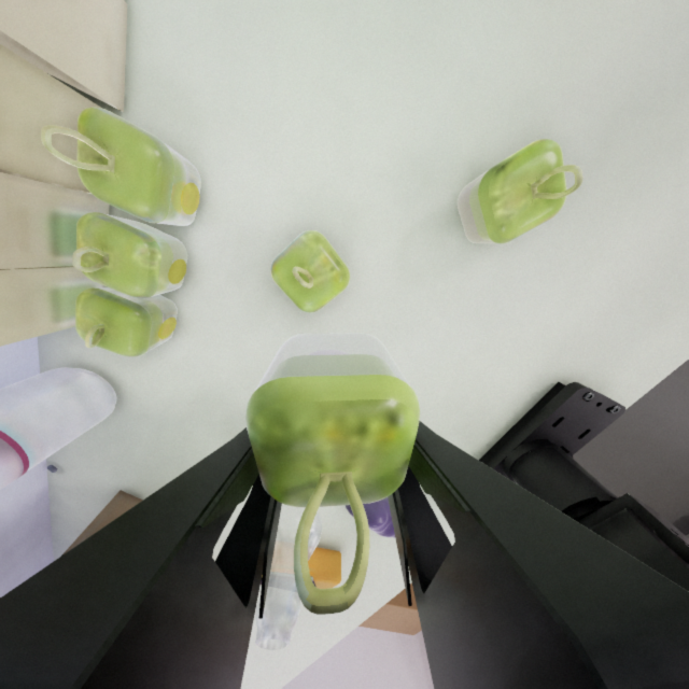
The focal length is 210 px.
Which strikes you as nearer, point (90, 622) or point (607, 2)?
point (90, 622)

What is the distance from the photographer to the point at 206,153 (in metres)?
0.147

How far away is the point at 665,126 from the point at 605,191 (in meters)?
0.045

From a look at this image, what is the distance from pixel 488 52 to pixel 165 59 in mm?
200

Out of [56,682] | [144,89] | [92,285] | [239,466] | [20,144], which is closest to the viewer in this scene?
[56,682]

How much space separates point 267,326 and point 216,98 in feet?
0.512

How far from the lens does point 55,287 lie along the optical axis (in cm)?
14.7

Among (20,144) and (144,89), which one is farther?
(144,89)

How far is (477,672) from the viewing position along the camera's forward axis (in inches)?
1.49

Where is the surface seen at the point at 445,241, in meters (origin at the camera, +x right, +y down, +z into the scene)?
(0.082, -0.084, 0.171)

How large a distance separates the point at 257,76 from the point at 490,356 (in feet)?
0.935

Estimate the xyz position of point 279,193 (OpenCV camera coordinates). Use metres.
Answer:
(-0.049, -0.113, 0.157)

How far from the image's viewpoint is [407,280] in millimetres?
183

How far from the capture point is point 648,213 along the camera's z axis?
0.546 ft

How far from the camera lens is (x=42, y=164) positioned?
0.391 ft

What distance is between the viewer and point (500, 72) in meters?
0.134

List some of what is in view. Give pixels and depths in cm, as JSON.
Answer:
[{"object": "tall water bottle", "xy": [31, 437], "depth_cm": 15.5}, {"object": "green case", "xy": [360, 455], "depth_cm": 5.0}]

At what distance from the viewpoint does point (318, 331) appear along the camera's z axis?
7.84 inches
